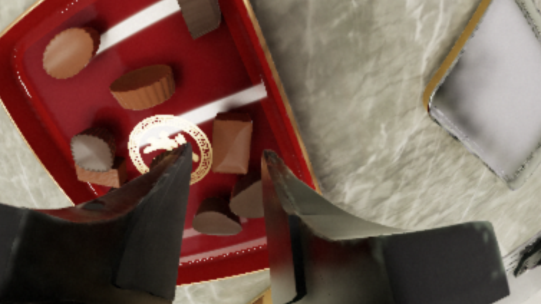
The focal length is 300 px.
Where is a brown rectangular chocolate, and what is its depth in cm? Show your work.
Position in the image: (234, 154)
Opposite edges: (212, 142), (250, 143)
Size in pixels = √((250 − 212)² + (143 − 142)²) = 38 px
Actual size ≈ 2.2 cm
Depth = focal length × actual size / size in pixels = 300 × 2.2 / 38 = 17.4 cm
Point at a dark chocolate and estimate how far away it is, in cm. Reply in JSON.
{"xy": [205, 9], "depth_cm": 12.9}
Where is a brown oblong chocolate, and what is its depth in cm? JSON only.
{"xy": [72, 49], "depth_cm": 13.8}
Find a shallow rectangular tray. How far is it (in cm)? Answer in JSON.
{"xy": [515, 108], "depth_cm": 18.1}
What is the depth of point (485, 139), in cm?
19.4
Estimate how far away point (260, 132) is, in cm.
18.0
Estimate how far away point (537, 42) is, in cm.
15.5
